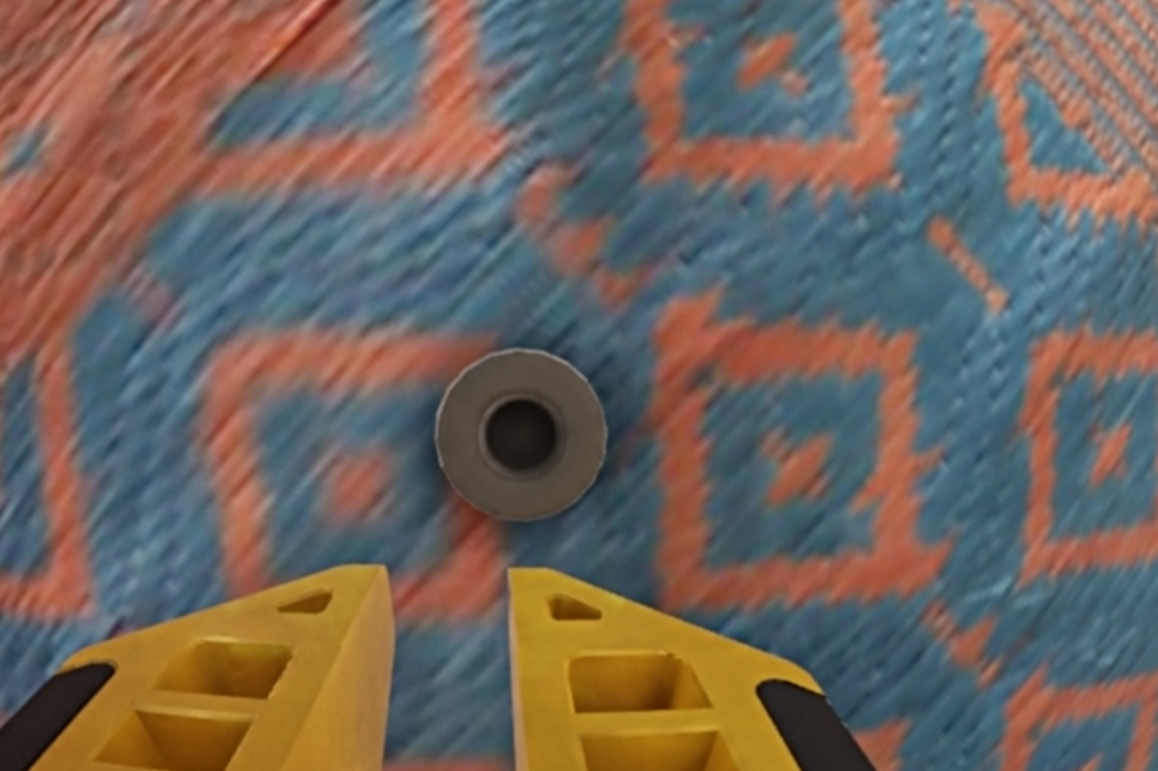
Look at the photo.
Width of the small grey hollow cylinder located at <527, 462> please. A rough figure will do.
1 inch

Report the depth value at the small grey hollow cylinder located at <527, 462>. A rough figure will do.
5 inches

